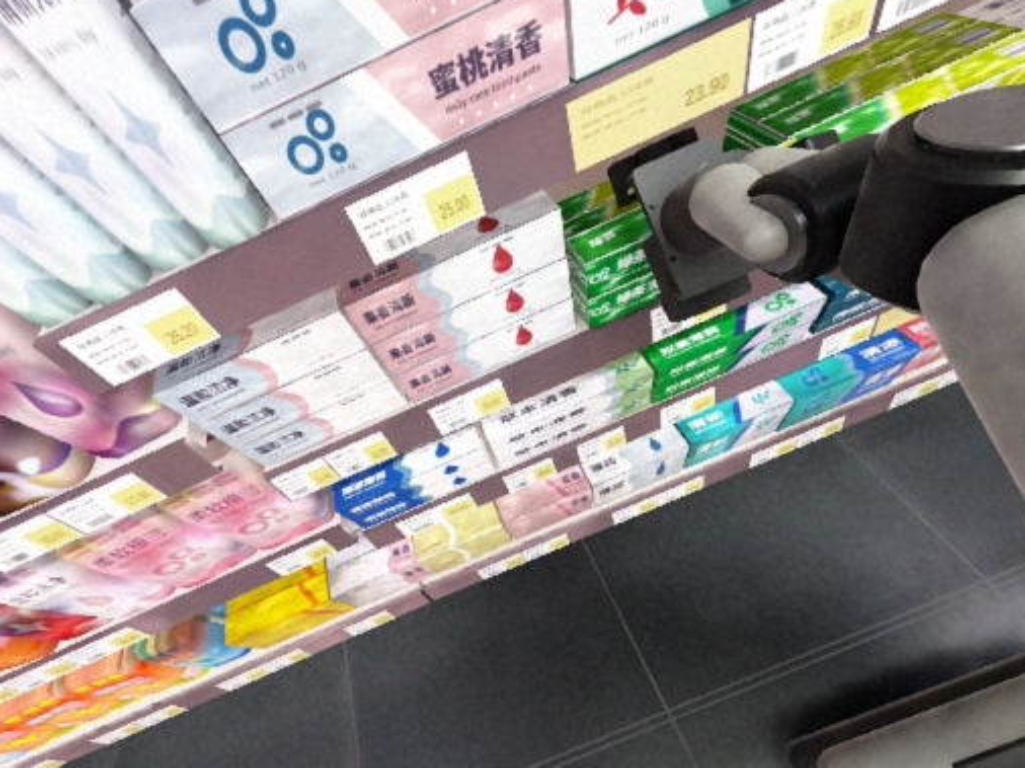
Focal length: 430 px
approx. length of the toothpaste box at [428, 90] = 197 millimetres.
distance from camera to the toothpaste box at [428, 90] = 244 millimetres.
